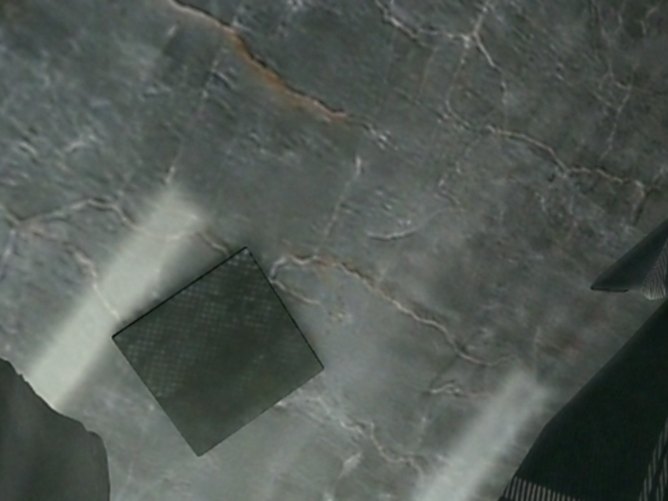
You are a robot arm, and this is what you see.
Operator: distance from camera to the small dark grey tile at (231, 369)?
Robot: I'd estimate 0.288 metres.
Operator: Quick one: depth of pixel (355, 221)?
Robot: About 0.292 metres.
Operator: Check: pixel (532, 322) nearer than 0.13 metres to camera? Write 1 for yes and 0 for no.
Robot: 0
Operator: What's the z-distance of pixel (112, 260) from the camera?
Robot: The depth is 0.275 metres.
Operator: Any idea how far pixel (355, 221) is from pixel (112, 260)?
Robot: It's about 0.057 metres.
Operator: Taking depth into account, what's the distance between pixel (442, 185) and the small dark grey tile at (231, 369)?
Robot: Looks like 0.066 metres.
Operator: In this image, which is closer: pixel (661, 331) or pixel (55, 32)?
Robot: Pixel (661, 331) is nearer the lens.
